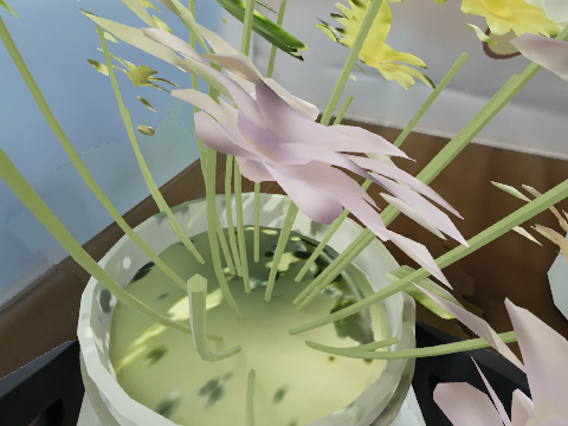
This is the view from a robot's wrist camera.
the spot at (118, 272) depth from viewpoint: 10.9 centimetres.
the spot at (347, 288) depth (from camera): 11.2 centimetres.
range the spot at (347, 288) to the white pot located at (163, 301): 5.0 centimetres.
